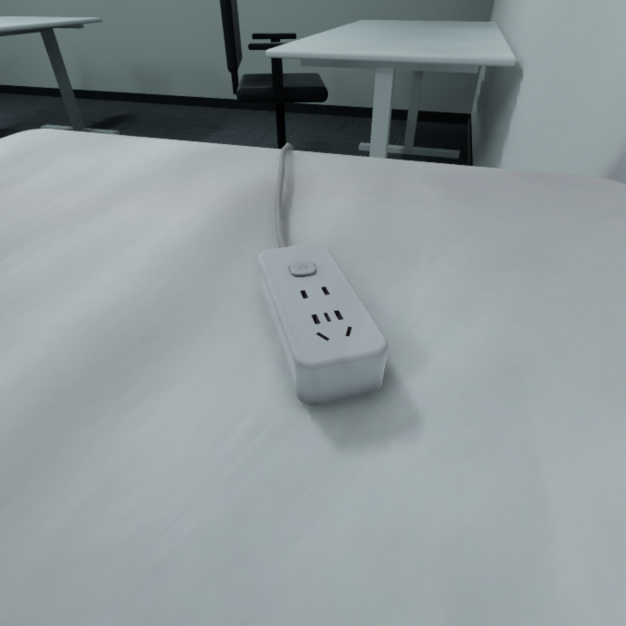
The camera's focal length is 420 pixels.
Give the depth of the power strip cord near <279, 209> relative to the camera. Give it in millimetres. 379 mm
What's the z-distance of the white power strip near <320, 360> from the camera? Give it in millimetres. 201 mm
What is the depth value of point <139, 521>? Give it in millimetres. 170 mm
Tell me the distance from the viewpoint to point <21, 571>. Give it in millimetres. 156 mm
What's the 3D distance the power strip cord near <279, 209> to the white power strip near <320, 360>? Give it in millimetres. 215 mm
What depth would a depth sensor at the camera report for point <545, 332>? Give it in millimetres. 262 mm
What depth does the camera see point <129, 362> at? Give it in millimetres. 243 mm
